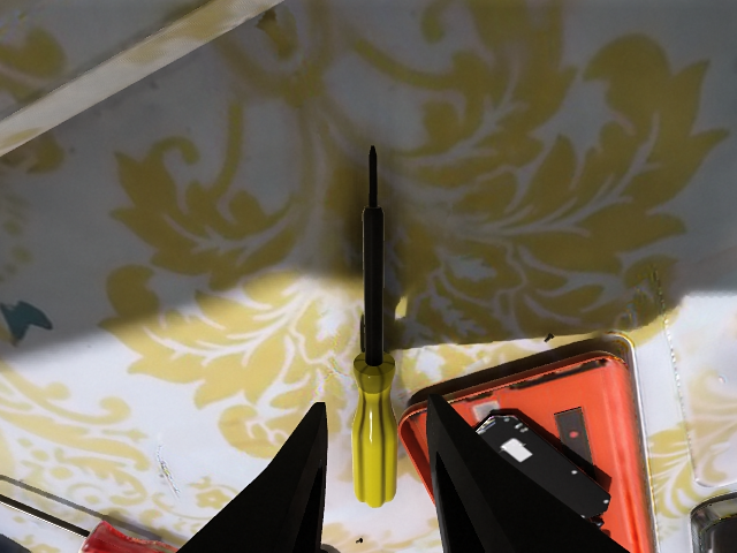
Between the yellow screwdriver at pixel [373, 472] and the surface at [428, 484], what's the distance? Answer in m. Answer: My estimate is 0.033 m.
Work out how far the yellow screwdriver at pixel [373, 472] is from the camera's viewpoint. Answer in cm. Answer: Estimated at 13.3 cm.
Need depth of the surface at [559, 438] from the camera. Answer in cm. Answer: The camera is 14.8 cm from the surface at [559, 438].
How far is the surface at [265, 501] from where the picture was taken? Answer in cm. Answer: Looks like 6.6 cm.
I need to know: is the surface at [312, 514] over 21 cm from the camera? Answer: no
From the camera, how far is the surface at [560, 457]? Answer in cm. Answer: That's 14.6 cm.
